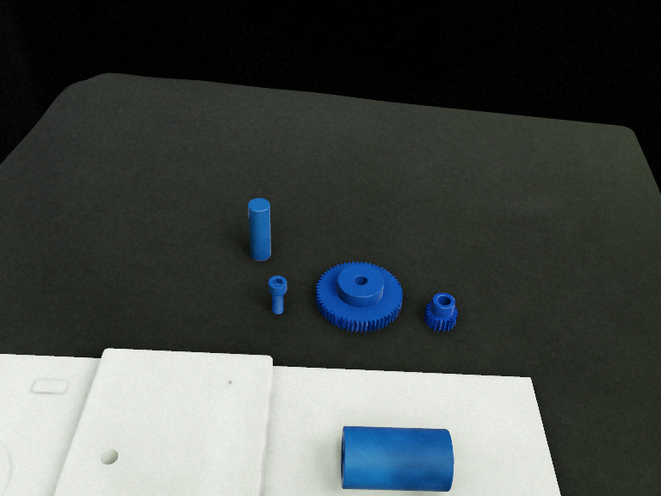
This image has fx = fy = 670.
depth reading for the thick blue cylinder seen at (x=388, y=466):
0.349 m.
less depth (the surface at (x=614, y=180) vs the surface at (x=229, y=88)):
The surface at (x=614, y=180).
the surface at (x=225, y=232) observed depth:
0.537 m.
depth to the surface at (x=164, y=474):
0.356 m.
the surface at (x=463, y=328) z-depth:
0.471 m.
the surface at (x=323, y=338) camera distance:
0.458 m.
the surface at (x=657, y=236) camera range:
0.558 m.
